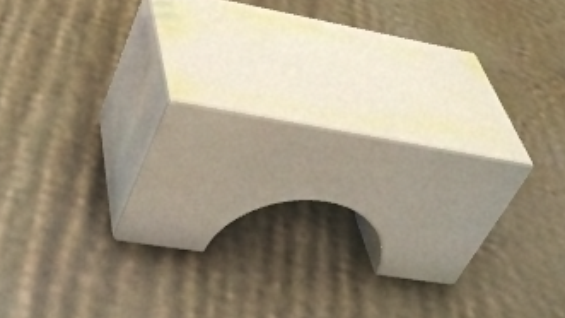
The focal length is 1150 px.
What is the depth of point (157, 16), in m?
0.177
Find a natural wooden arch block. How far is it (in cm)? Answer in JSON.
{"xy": [243, 127], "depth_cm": 16.6}
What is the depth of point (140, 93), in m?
0.176
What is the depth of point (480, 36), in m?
0.277
